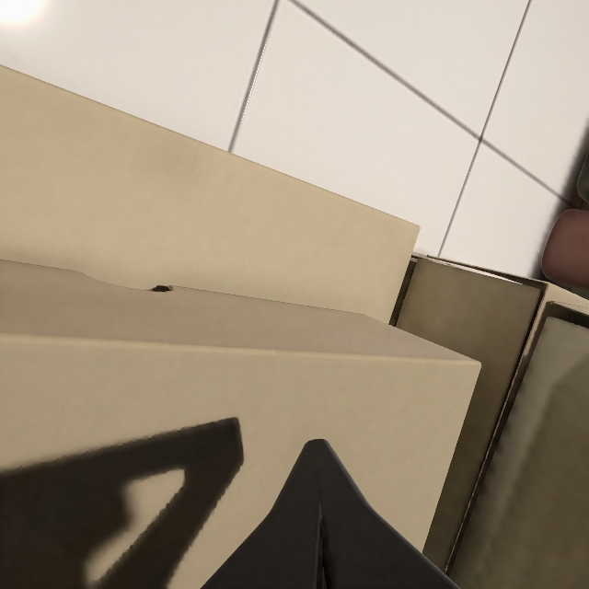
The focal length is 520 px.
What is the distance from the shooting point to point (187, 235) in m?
0.188

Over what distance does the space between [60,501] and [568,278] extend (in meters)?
0.483

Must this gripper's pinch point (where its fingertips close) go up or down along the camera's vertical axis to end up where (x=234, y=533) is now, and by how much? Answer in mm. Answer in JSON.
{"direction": "down", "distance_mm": 27}

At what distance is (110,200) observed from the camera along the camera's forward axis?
16.8cm

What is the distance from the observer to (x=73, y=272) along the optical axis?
15.9cm

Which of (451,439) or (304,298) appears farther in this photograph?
(304,298)

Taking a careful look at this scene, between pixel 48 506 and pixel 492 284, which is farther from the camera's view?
pixel 492 284

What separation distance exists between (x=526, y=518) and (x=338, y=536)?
0.180m

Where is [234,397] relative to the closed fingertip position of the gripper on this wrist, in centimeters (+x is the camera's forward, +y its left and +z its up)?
(1.4, 2.0, 1.1)

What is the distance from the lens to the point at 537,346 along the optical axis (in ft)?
0.723

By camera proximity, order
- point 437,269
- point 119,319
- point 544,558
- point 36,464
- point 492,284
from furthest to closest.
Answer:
point 437,269 > point 492,284 > point 544,558 > point 119,319 > point 36,464

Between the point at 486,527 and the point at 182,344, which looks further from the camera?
the point at 486,527

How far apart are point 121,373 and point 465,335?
0.179m

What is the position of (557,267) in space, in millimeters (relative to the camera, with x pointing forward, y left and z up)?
(483, -243, 25)

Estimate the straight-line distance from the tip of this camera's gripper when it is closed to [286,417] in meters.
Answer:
0.028

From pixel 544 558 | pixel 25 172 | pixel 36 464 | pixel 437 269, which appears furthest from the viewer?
pixel 437 269

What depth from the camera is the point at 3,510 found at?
10.0 centimetres

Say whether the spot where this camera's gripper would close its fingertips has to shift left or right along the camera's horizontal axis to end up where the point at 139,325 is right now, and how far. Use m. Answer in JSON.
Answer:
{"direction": "left", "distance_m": 0.041}

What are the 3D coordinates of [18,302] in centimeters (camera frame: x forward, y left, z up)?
(11.5, 6.0, -0.2)

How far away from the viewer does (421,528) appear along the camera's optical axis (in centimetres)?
19.7

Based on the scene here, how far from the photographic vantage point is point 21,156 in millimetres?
149

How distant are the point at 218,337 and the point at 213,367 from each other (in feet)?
0.037

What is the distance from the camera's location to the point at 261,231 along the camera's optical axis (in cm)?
20.7

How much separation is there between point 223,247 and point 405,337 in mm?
79

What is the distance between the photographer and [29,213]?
0.155 meters

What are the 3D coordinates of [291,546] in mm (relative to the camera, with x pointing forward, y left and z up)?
(66, 0, -32)

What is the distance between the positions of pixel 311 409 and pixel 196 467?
3.5 cm
